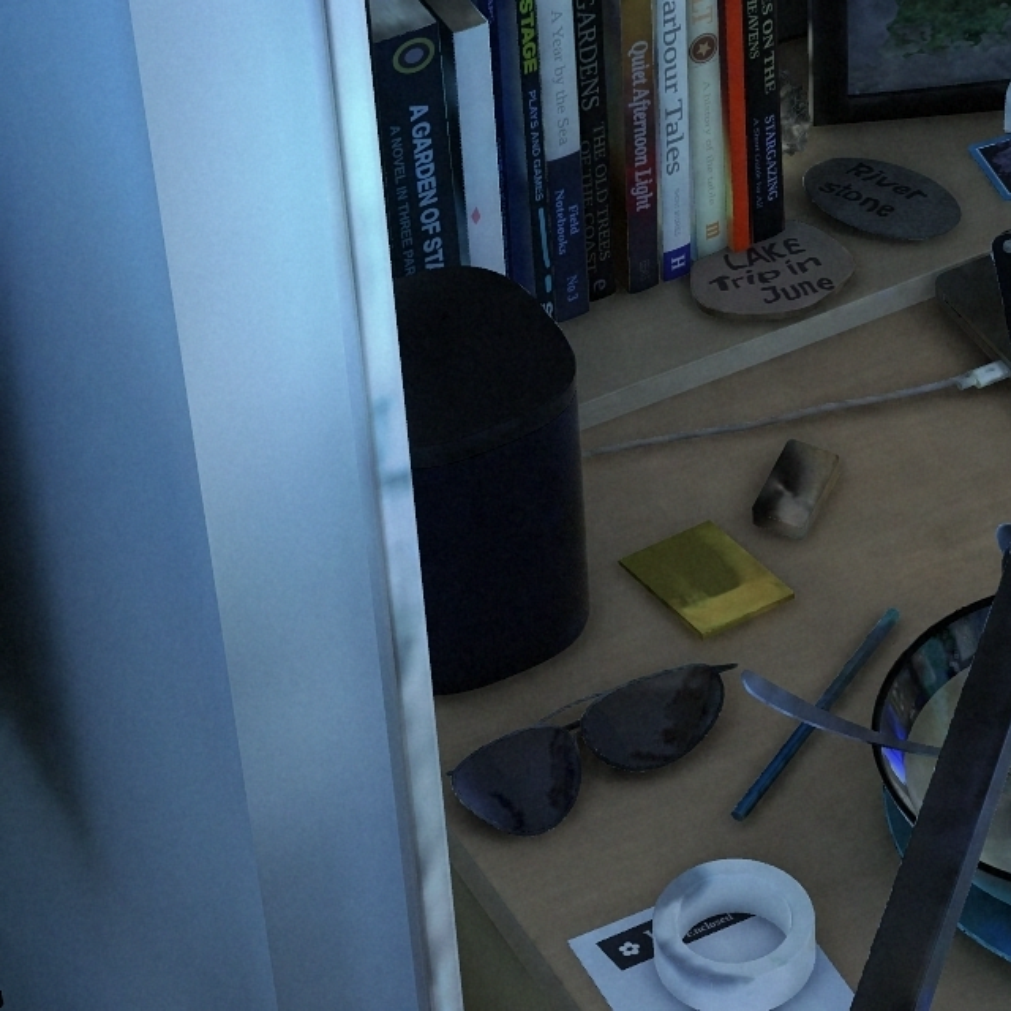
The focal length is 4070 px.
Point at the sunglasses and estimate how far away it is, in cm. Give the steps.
Location: (495, 785)
Edge pixels: (470, 810), (723, 684)
Size in the image = √((723 − 470)² + (810 − 684)²) = 283 px
Physical size ≈ 13.8 cm
Depth = focal length × physical size / size in the image = 4070 × 13.8 / 283 = 198.5 cm
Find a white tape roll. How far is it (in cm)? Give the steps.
Location: (680, 904)
Edge pixels: (652, 935), (814, 935)
Size in the image = 814 − 652 = 162 px
Physical size ≈ 7.2 cm
Depth = focal length × physical size / size in the image = 4070 × 7.2 / 162 = 180.9 cm
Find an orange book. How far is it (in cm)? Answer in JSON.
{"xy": [725, 35], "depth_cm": 208.7}
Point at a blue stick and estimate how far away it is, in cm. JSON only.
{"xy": [871, 642], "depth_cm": 197.7}
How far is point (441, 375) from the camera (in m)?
1.891
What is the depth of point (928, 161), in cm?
223.8
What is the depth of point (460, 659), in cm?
194.5
